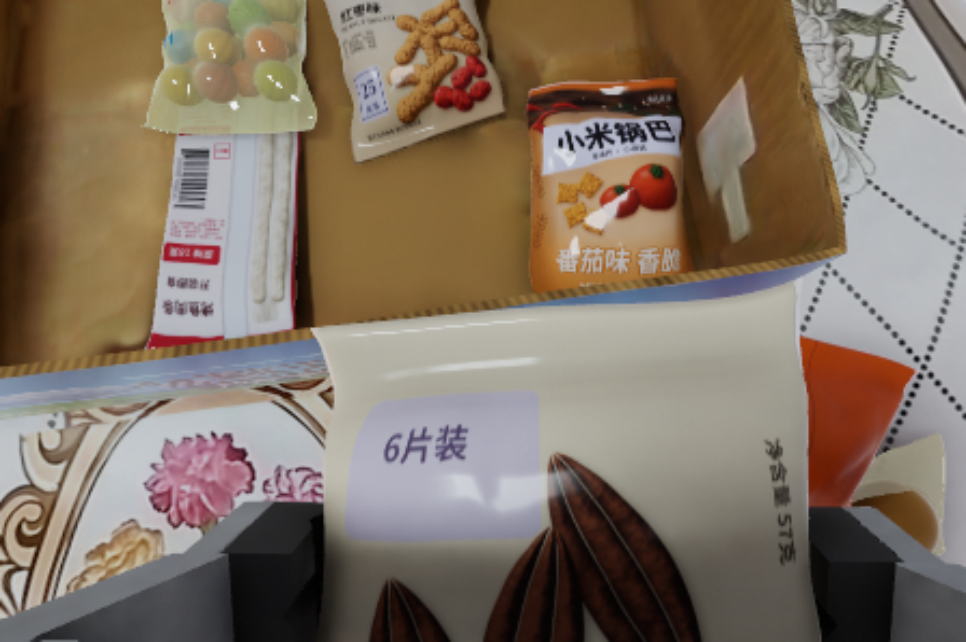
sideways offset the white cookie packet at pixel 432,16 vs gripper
Left 56 mm.

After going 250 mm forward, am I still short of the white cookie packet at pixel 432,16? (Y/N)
N.

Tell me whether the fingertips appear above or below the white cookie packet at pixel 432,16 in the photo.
Below.

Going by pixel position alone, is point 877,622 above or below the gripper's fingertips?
Below.

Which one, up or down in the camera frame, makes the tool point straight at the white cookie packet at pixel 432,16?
Up.

